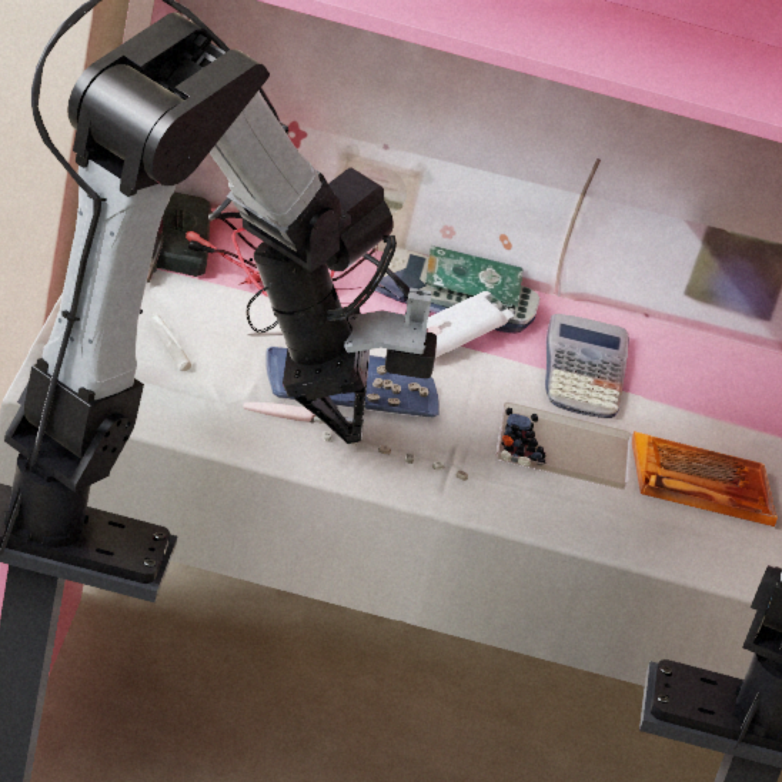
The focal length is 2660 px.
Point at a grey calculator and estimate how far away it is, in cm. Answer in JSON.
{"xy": [585, 367], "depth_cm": 257.3}
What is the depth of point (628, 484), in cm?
244.7
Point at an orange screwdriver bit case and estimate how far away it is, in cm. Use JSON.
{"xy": [687, 467], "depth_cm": 247.7}
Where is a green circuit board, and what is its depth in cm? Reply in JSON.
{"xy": [461, 273], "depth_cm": 263.3}
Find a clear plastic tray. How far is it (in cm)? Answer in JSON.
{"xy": [587, 461], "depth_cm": 245.7}
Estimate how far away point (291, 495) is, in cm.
234.3
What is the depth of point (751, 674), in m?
2.175
